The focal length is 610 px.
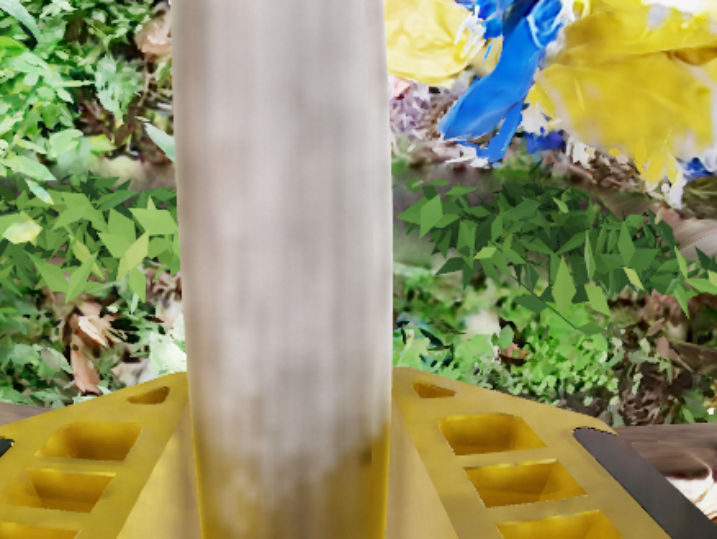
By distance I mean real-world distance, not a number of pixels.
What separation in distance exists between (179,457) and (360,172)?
0.042m

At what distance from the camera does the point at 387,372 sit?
0.246 ft

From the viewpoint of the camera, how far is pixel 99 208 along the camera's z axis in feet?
2.922

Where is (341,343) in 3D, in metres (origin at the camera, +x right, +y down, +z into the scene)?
(-0.002, 0.008, 0.067)

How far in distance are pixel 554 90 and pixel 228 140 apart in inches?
32.95

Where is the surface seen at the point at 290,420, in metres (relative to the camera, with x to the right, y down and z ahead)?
(-0.007, 0.017, 0.067)

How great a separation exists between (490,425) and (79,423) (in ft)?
0.175

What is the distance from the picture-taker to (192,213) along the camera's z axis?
67 millimetres

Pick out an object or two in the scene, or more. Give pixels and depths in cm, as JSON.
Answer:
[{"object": "long grey pipe", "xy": [249, 330], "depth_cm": 6.5}]

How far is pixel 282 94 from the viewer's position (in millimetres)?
61

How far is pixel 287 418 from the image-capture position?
0.067 meters

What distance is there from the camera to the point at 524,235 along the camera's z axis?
1.045 metres

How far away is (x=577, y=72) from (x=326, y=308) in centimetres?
78.8

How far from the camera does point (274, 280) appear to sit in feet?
0.210

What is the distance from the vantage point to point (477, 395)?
8.1 cm
